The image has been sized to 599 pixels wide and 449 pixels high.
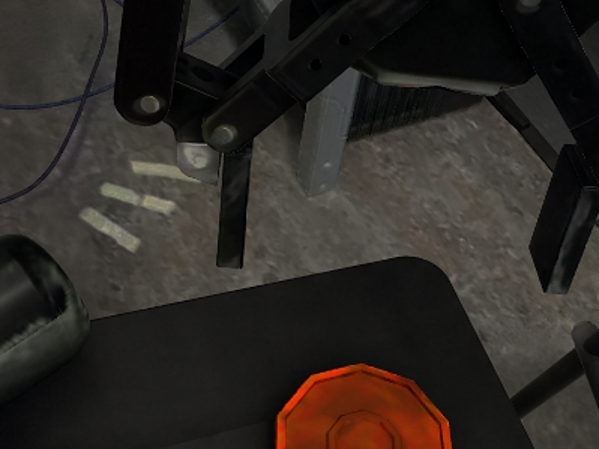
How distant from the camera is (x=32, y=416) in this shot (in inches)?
12.50

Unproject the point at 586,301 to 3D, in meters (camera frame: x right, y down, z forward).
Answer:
(0.434, 0.116, 1.311)

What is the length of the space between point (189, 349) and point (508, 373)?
951mm

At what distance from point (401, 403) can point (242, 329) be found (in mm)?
73

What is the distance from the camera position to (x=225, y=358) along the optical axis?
1.117ft

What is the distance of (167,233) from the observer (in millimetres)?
1301

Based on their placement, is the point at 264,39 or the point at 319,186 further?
the point at 319,186

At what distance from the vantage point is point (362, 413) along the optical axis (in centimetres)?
30.8

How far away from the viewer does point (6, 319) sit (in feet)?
0.94

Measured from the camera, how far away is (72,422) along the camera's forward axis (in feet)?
1.04

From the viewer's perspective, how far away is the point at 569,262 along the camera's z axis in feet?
0.78

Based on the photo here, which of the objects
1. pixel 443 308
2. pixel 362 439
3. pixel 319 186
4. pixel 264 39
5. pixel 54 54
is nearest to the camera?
pixel 264 39

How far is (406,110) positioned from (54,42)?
24.06 inches

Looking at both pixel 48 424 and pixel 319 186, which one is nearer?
pixel 48 424

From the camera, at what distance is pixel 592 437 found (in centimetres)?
116.8

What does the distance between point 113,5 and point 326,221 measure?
1.973ft

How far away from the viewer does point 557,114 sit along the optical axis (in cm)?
156.8

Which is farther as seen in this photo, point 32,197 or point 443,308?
point 32,197

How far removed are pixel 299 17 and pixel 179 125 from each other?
4.0cm

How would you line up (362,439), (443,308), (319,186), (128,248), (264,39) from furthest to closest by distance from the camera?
(319,186)
(128,248)
(443,308)
(362,439)
(264,39)

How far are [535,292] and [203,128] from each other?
1.17 metres

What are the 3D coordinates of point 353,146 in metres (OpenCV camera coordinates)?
(0.090, -0.130, 1.457)

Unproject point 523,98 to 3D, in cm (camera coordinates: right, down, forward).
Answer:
(40.9, -23.1, 158.5)
